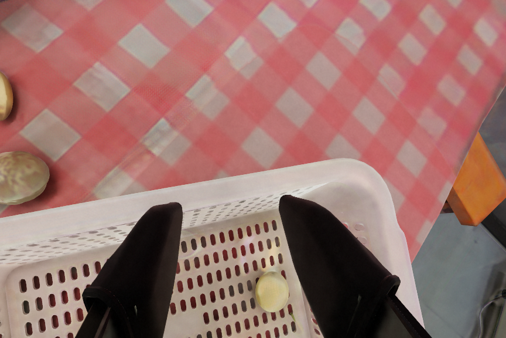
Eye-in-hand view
> Is the spot at pixel column 7, row 94 still farther away than 9 cm along the line the tool tip is pointing?
Yes
> Is the spot at pixel column 271, row 178 or the spot at pixel column 349, row 184 nearer my end effector?
The spot at pixel column 271, row 178
> My fingers vs the spot at pixel column 7, row 94: how far apart, left to right (cm)? Round it.
Left 17 cm
> From the wrist camera's point of view, how high or low is the spot at pixel column 7, row 94 relative to the gripper's aim (cm)? Round it.
Up 2 cm
